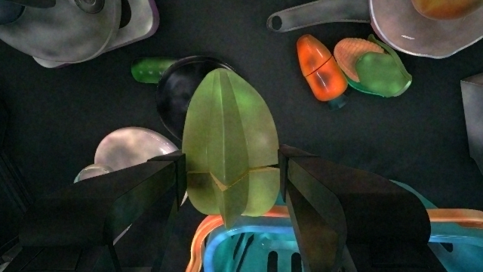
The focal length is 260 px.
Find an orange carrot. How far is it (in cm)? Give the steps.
Position in the image: (327, 77)
Edges: (301, 36), (341, 106)
Apparent span = √((341 - 301)² + (106 - 36)²) = 81 px
Real span ≈ 8.0 cm
Distance from the camera = focal length · real span / apparent span = 260 · 8.0 / 81 = 25.7 cm
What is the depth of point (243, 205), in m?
0.124
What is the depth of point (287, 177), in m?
0.113
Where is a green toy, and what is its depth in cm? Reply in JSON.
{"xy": [216, 150], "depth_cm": 11.0}
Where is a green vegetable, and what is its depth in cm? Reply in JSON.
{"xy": [142, 68], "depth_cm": 29.2}
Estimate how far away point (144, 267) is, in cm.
9.1
